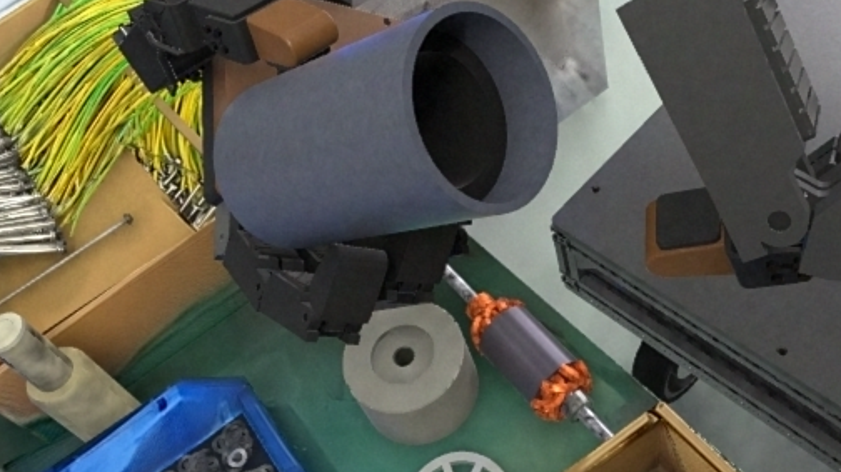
the grey motor housing seen at (359, 165)_width: 7.0 cm.
the grey motor housing seen at (359, 165) length estimate: 13.7 cm.
camera depth of the beige stepped cylinder seen at (60, 381): 62.2 cm.
measured distance the grey motor housing seen at (359, 165) to the beige stepped cylinder seen at (60, 381): 42.0 cm.
